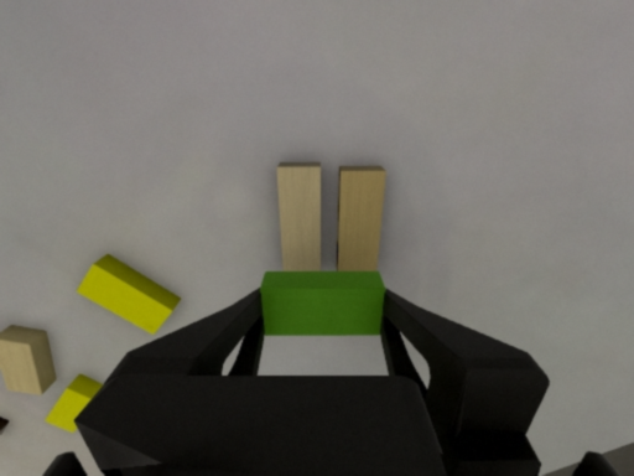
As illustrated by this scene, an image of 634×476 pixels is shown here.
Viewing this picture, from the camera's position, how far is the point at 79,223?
7.52 inches

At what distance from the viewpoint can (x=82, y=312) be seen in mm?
222

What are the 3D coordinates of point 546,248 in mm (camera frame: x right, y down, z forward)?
(154, 7, 195)

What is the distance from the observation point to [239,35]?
14.7cm

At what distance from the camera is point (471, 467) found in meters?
0.070

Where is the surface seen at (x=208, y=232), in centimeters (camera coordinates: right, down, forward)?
(-7.2, -0.4, 19.3)

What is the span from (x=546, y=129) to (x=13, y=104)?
0.979ft

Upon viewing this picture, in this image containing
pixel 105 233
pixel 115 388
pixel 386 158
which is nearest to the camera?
pixel 115 388

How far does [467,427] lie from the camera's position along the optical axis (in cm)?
7.3

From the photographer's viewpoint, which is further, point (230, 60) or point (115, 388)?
point (230, 60)

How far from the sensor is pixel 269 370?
0.246 metres

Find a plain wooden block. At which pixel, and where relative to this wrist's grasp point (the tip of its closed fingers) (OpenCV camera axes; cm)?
(36, 376), offset (-22.4, 7.9, 8.4)

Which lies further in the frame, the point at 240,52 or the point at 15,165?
the point at 15,165

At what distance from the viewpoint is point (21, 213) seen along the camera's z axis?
0.189 metres

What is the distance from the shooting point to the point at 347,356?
0.238m

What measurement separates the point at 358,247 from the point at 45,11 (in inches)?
7.93

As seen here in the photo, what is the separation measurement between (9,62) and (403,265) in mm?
253

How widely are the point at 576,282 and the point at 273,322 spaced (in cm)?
21.6
